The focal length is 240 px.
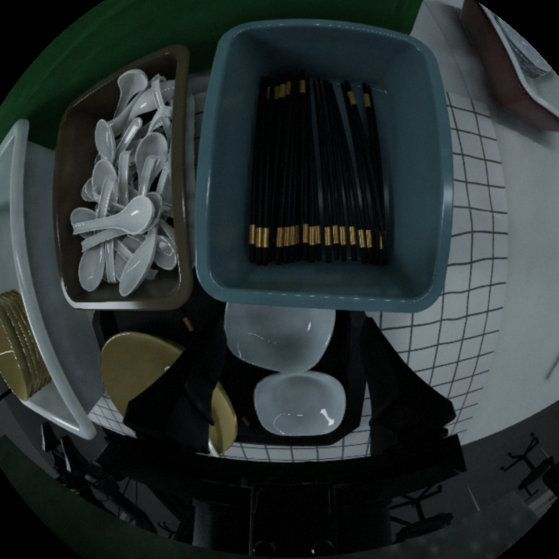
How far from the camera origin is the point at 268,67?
0.664 ft

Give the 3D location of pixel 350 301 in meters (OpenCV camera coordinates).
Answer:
(0.059, 0.018, 0.189)

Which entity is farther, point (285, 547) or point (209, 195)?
point (209, 195)

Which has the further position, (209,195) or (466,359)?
(466,359)

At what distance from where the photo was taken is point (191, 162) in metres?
0.245

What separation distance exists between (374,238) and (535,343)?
17.14 inches

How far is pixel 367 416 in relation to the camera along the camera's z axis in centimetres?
31.5

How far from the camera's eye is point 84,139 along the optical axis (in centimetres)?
22.2

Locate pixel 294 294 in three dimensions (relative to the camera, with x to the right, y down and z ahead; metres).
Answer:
(0.012, 0.012, 0.193)

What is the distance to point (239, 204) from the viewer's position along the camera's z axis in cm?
23.7

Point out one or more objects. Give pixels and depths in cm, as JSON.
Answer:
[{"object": "white dish", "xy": [306, 401], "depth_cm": 30.8}, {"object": "piled spoon", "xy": [143, 255], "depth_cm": 24.1}, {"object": "white spoon", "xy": [123, 220], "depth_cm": 22.2}]

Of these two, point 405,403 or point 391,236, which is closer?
point 405,403

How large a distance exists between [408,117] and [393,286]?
0.188 meters

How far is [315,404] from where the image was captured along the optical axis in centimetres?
30.8

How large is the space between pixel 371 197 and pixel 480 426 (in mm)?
535

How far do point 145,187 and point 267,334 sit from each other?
23.3 centimetres

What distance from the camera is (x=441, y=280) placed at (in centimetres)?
17.6

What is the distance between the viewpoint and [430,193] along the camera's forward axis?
0.576ft
